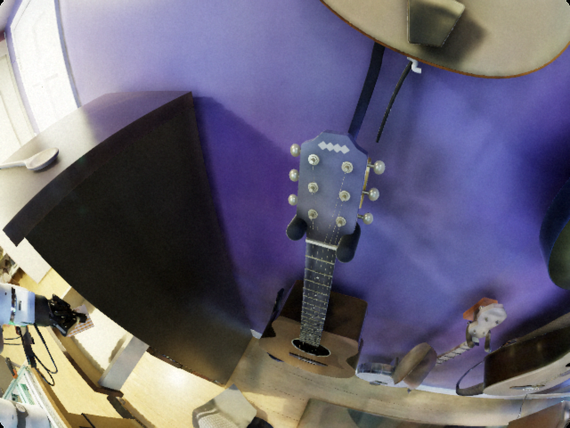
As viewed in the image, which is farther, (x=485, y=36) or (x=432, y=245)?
(x=432, y=245)

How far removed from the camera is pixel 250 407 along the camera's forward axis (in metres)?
1.08

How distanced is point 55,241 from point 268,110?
0.41m

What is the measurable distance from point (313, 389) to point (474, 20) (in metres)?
1.65

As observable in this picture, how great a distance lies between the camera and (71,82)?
21.92 inches

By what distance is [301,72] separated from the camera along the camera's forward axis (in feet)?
1.10

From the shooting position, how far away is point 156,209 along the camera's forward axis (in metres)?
0.43

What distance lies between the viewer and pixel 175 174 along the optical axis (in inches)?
17.81

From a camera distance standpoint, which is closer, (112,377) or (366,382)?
(112,377)

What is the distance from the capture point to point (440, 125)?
0.29m

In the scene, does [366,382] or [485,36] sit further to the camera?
[366,382]

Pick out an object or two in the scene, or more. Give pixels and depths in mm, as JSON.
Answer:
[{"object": "wooden spoon", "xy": [36, 164], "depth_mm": 234}, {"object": "guitar hanger", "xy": [342, 249], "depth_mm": 278}, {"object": "acoustic guitar", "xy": [305, 338], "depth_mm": 584}]

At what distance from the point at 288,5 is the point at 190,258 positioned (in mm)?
584

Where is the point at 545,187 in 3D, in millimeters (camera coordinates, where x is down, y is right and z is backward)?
(-46, 452, -245)

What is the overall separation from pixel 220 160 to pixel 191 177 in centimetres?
8.0

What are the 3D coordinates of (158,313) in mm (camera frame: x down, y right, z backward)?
(244, -310, -509)

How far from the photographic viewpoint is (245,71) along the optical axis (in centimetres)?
36.7

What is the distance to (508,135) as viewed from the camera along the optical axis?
24.3 cm
